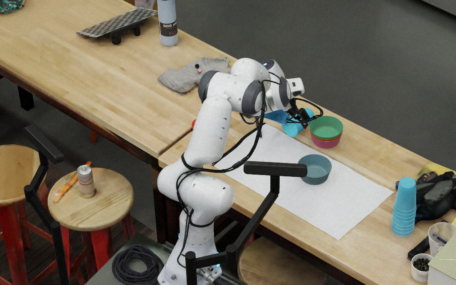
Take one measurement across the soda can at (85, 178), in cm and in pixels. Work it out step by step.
Physical size ≈ 11.6 cm
Edges: (83, 165), (88, 194)
Size in the image = √((88 − 83)² + (194 − 165)²) = 29 px
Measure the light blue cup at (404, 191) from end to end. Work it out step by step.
Physical size ≈ 13.1 cm
Edges: (404, 177), (404, 215)
Size in the image = 215 − 177 = 38 px
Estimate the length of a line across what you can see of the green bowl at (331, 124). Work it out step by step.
Physical size ≈ 12.0 cm
Edges: (309, 127), (343, 127)
Size in the image = 343 − 309 = 34 px
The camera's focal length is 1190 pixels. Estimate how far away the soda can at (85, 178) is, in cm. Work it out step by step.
Distance from the camera = focal length × physical size / size in the image = 1190 × 11.6 / 29 = 476.0 cm
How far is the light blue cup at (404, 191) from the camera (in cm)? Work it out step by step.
Distance from the camera = focal length × physical size / size in the image = 1190 × 13.1 / 38 = 410.2 cm
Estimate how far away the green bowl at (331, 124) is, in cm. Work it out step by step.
Distance from the camera = focal length × physical size / size in the image = 1190 × 12.0 / 34 = 420.0 cm
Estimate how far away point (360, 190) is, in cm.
412.3
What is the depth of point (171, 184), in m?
3.686
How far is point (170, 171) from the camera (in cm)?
369.7
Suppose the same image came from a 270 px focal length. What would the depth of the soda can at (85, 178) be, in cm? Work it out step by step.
Distance from the camera = focal length × physical size / size in the image = 270 × 11.6 / 29 = 108.0 cm
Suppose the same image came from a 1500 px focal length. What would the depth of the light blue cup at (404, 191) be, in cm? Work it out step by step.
Distance from the camera = focal length × physical size / size in the image = 1500 × 13.1 / 38 = 517.1 cm
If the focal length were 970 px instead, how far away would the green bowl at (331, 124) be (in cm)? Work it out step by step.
Distance from the camera = focal length × physical size / size in the image = 970 × 12.0 / 34 = 342.4 cm
